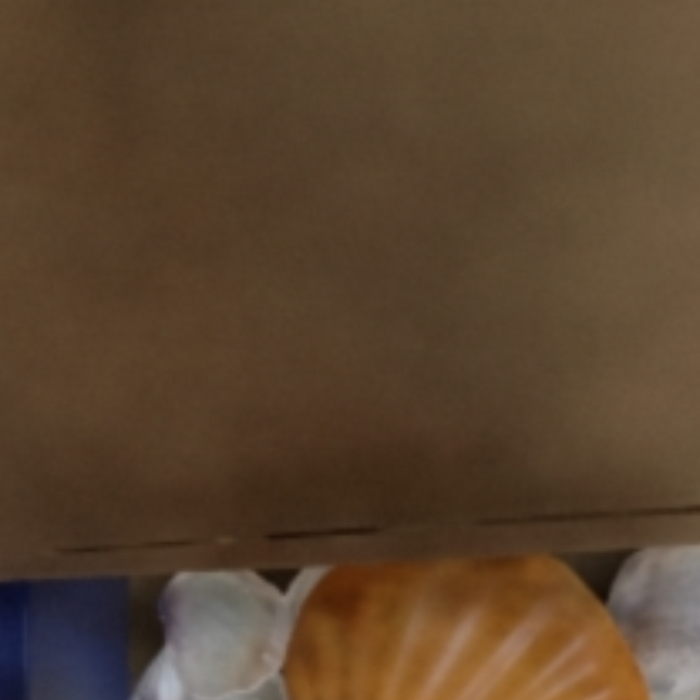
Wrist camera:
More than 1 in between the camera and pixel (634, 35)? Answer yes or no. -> Yes
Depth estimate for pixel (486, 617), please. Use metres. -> I'd say 0.130 m.
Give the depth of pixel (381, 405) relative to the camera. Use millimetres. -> It's about 76 mm away.
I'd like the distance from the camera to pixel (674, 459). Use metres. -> 0.082 m from the camera.
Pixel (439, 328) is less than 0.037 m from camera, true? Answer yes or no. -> No
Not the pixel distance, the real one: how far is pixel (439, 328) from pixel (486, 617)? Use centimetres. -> Straight line: 7.6 cm.
